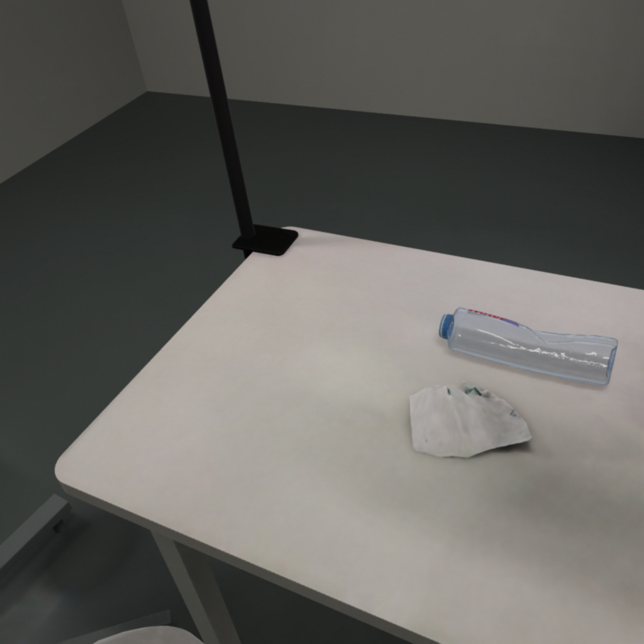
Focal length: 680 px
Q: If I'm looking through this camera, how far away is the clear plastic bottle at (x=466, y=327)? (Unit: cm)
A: 87cm.
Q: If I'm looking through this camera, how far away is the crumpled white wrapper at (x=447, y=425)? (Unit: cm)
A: 78cm.
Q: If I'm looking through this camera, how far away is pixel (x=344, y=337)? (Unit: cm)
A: 96cm.
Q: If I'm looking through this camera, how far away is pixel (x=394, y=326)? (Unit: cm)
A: 96cm.
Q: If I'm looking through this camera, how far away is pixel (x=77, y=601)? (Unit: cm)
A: 151cm.
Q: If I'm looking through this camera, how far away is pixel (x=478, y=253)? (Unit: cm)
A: 236cm.
